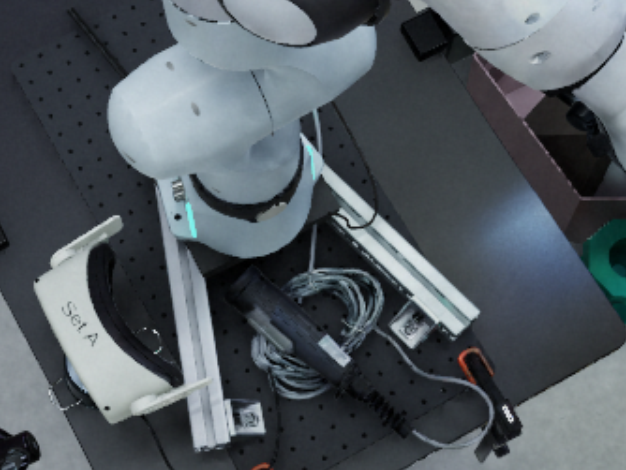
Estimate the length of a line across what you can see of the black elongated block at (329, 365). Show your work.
Physical size ≈ 24.8 cm
Opposite edges: (236, 279), (406, 436)
Size in pixels = sqrt((406 - 236)^2 + (436 - 279)^2) = 231 px
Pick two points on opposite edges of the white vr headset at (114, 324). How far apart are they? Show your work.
Physical size ≈ 20.3 cm
Opposite edges: (69, 245), (162, 408)
Size in pixels = sqrt((162 - 69)^2 + (408 - 245)^2) = 188 px
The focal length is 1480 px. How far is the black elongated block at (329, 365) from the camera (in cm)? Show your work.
Depth = focal length * physical size / size in pixels = 1480 * 24.8 / 231 = 158.9 cm
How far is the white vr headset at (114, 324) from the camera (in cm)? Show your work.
Depth = focal length * physical size / size in pixels = 1480 * 20.3 / 188 = 159.8 cm
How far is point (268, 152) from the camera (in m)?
1.41
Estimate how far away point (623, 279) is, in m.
2.18
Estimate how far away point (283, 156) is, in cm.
142.1
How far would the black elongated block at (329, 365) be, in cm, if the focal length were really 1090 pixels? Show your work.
Depth = focal length * physical size / size in pixels = 1090 * 24.8 / 231 = 117.0 cm
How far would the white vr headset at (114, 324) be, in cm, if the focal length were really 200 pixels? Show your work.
Depth = focal length * physical size / size in pixels = 200 * 20.3 / 188 = 21.6 cm
